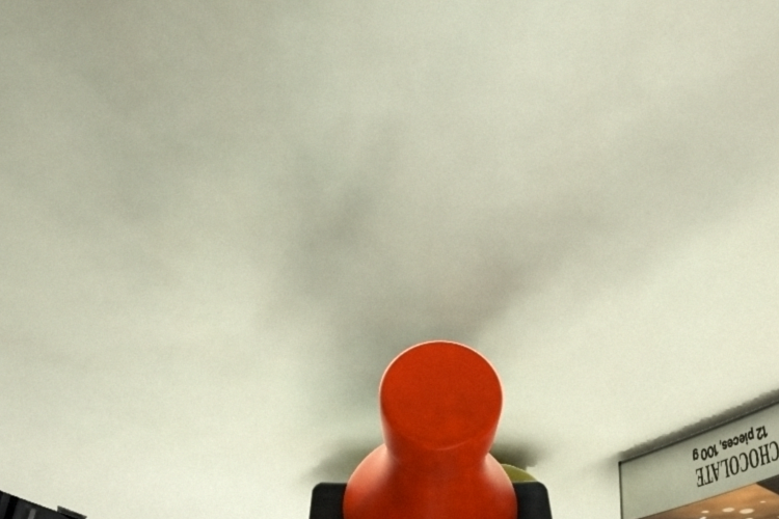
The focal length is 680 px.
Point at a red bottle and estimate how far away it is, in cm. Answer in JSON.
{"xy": [435, 504], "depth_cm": 8.7}
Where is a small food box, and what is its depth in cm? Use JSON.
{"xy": [753, 483], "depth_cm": 15.6}
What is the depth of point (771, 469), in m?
0.153
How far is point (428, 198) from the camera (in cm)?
11.6
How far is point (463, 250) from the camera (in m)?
0.127
